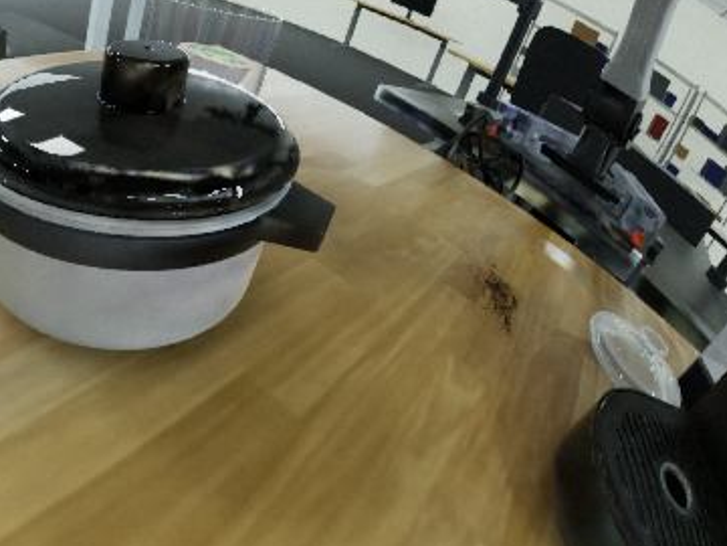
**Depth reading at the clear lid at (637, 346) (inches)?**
11.6 inches

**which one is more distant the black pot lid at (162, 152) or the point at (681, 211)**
the point at (681, 211)

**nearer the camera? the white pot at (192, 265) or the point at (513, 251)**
the white pot at (192, 265)

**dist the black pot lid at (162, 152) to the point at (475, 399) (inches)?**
6.5 inches

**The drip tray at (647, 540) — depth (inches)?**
5.5 inches

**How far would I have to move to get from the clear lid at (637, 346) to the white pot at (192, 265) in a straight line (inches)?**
11.8 inches

